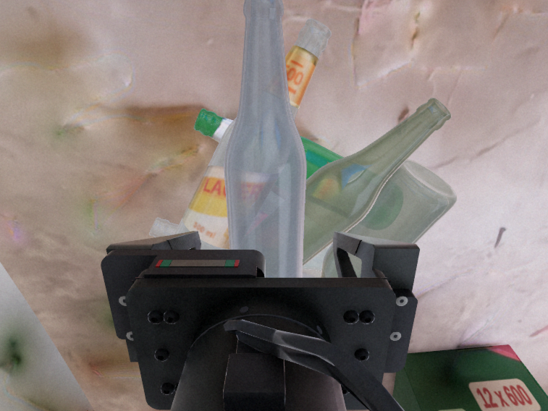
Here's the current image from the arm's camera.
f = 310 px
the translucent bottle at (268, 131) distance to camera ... 0.233 m
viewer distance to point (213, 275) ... 0.121 m
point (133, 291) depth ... 0.116 m
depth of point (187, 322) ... 0.121 m
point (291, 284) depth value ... 0.118 m
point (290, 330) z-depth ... 0.104 m
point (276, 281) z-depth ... 0.119 m
